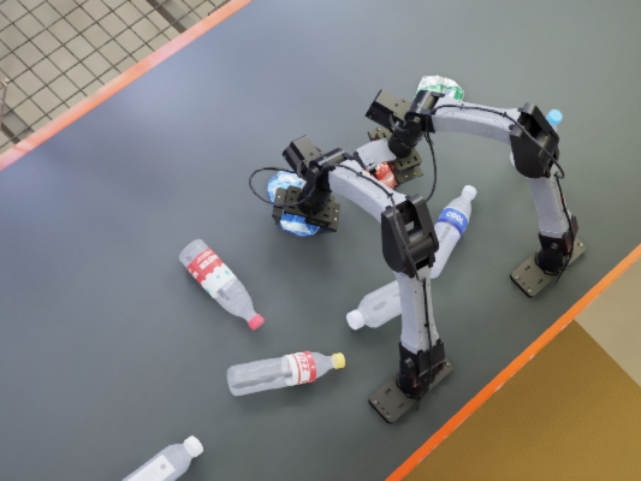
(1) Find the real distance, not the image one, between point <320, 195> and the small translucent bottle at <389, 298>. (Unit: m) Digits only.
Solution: 0.27
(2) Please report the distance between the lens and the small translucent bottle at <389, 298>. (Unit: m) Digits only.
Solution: 3.20
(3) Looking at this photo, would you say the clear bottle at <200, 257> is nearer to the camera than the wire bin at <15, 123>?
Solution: Yes
